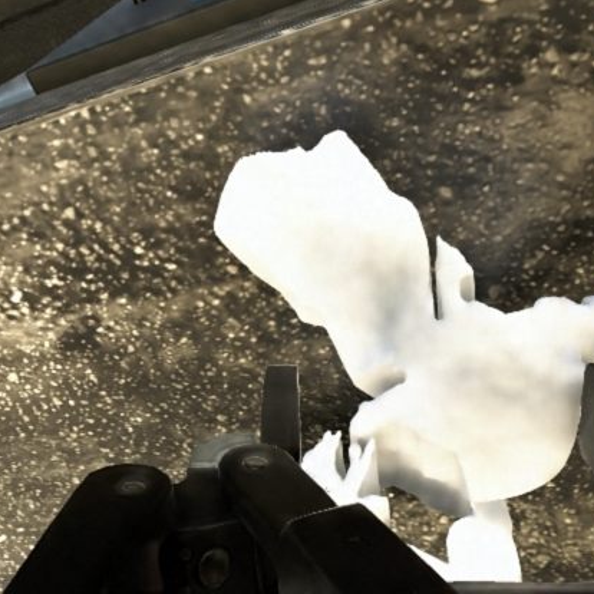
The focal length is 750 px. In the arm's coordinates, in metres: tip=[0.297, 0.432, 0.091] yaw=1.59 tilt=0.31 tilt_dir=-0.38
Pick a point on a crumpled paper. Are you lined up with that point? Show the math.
Crumpled paper: at (323, 218)
Going straight down, the gripper lands at: (429, 356)
Error right in the image ≈ -0.027 m
Error up in the image ≈ 0.022 m
Image right, in the arm's axes = (cos(yaw), sin(yaw)) = (cos(1.59), sin(1.59)) = (-0.019, 1.000)
Image up, in the arm's axes = (-sin(yaw), cos(yaw)) = (-1.000, -0.019)
Move = error right × image right + error up × image up = -0.027 × (-0.019, 1.000) + 0.022 × (-1.000, -0.019) = (-0.021, -0.027) m
Target = tip + move = (0.297, 0.432) + (-0.021, -0.027) = (0.276, 0.405) m
Distance to move = √((-0.021)² + (-0.027)²) = 0.034 m
Lined up (within 0.02 m)? 0.034 ≥ 0.02, so no
